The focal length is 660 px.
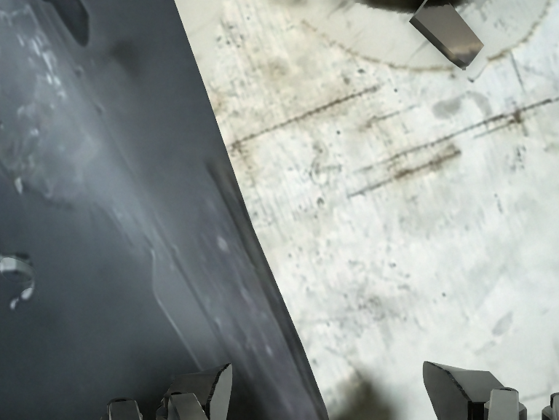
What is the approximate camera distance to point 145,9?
27.3cm

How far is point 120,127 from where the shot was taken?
0.26 meters

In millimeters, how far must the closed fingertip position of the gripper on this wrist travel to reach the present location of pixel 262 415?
55

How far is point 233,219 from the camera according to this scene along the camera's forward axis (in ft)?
0.91

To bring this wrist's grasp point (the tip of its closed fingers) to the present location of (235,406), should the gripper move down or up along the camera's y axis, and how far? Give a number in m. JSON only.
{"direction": "down", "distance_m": 0.024}

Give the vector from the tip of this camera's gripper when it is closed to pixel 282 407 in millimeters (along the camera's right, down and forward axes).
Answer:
(-15, 26, 45)

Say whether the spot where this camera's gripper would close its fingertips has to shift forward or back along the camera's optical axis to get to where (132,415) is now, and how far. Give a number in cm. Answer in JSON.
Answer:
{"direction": "back", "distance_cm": 9.0}

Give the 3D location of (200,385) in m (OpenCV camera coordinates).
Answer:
(-0.022, 0.049, 0.185)

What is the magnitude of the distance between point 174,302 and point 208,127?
0.08 m

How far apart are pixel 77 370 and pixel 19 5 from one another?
141 millimetres

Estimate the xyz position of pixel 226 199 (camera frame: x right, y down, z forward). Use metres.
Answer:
(-0.022, -0.004, 0.277)

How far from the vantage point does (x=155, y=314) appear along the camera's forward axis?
25.9 cm

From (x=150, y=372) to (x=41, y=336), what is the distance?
0.04 meters

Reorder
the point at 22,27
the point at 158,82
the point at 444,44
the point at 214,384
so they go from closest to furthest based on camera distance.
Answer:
the point at 214,384 < the point at 22,27 < the point at 158,82 < the point at 444,44

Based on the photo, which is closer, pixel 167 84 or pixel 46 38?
pixel 46 38

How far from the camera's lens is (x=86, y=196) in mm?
252

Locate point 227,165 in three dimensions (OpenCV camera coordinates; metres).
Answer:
(-0.022, -0.019, 0.284)

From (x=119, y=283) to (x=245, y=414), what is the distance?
0.241 feet

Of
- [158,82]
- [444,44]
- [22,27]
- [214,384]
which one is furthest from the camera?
[444,44]

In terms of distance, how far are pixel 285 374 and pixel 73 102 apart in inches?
5.47

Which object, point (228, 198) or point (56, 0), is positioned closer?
point (56, 0)

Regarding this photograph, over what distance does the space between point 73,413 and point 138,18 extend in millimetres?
160

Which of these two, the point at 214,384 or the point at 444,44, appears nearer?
the point at 214,384

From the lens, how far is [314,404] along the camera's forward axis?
289mm

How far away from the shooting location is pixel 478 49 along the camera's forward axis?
35.8cm

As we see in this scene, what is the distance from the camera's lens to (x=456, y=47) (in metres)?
0.36

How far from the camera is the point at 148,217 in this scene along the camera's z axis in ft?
0.84
